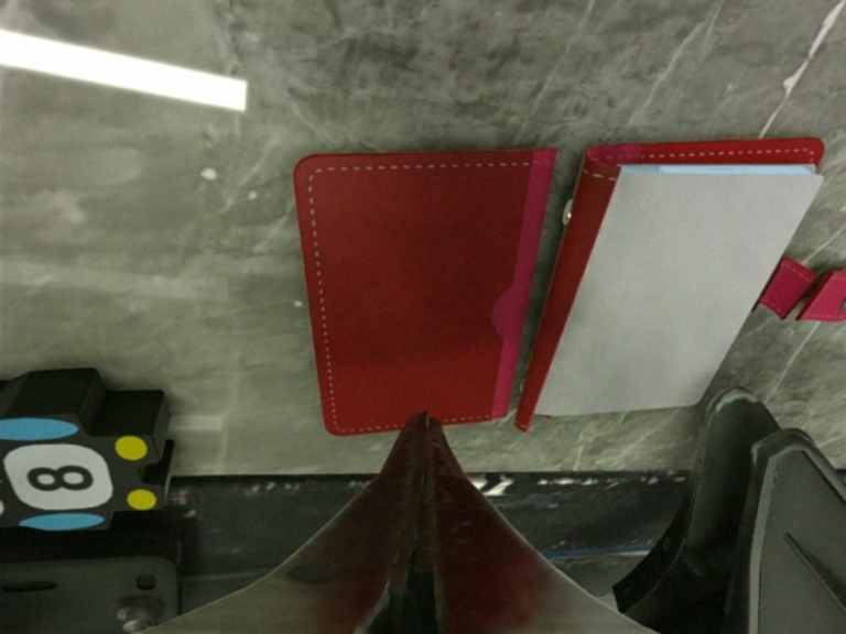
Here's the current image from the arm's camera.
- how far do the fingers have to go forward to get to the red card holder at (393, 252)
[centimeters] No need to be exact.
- 4 cm
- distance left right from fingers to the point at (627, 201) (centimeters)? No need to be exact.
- Right by 6 cm
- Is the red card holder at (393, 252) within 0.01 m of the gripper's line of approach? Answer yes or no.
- No
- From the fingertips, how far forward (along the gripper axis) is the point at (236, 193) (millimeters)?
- 38 mm
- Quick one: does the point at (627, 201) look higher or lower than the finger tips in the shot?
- Higher
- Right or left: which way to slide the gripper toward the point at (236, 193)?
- Left
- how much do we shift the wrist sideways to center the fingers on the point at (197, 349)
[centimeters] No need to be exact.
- Left by 7 cm
